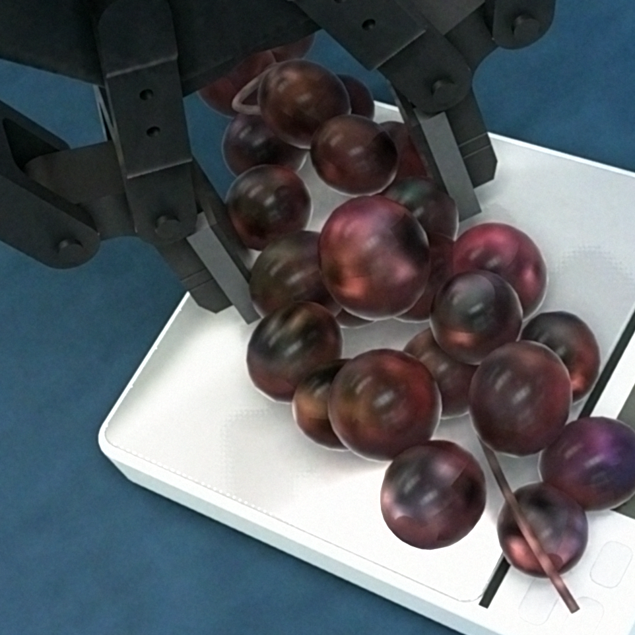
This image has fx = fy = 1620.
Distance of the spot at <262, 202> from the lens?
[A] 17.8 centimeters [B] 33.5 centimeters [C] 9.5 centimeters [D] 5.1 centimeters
B
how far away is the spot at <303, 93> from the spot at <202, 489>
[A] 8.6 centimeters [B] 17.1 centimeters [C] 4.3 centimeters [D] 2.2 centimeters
A
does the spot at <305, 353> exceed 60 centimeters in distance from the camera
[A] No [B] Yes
A
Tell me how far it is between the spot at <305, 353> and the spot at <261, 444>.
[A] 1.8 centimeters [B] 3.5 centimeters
B
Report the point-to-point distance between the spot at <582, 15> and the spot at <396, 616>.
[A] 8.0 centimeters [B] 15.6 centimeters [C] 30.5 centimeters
B
